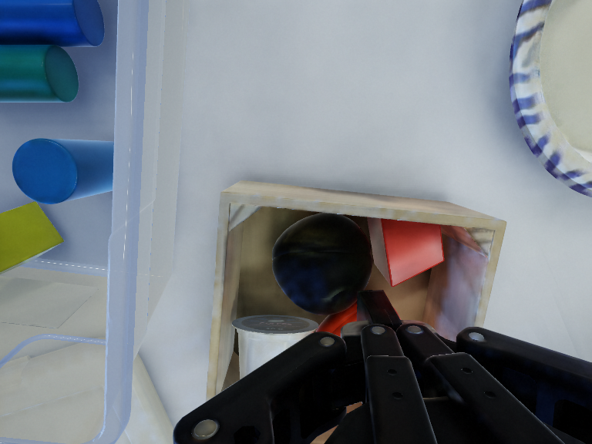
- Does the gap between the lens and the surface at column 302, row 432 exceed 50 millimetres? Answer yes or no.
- yes
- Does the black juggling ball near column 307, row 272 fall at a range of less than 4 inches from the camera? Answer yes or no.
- no
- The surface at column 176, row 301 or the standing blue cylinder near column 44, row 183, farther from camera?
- The surface at column 176, row 301 is deeper.
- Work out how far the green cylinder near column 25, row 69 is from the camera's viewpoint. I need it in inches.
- The depth is 7.0 inches.
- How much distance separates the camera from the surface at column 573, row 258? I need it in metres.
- About 0.231 metres.
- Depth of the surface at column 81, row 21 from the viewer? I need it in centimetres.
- About 17.7 centimetres.
